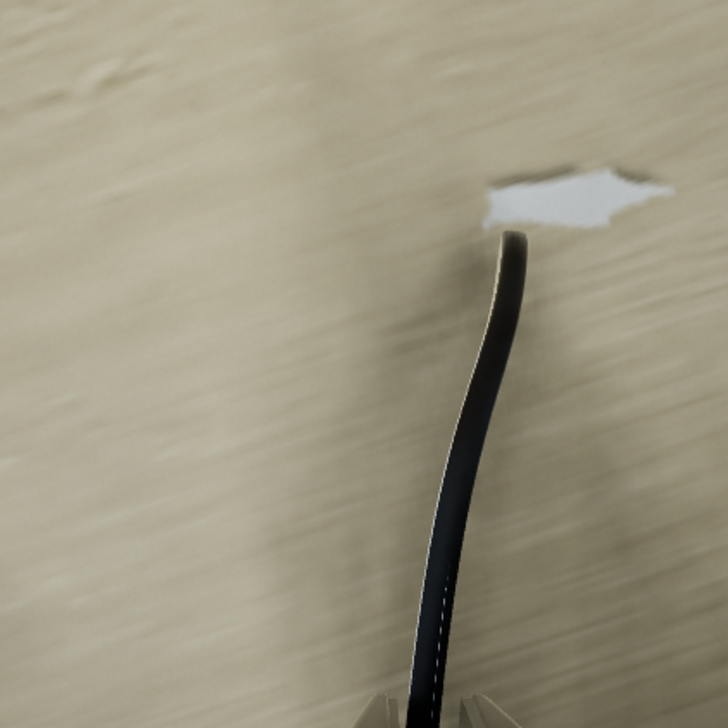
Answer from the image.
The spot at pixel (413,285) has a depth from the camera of 15.6 centimeters.
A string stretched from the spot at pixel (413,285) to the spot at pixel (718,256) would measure 4.6 centimeters.
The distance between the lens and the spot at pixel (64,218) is 15.6 centimeters.
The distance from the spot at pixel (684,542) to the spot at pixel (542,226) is 5.2 centimeters.
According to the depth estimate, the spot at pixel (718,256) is 15.6 centimeters from the camera.
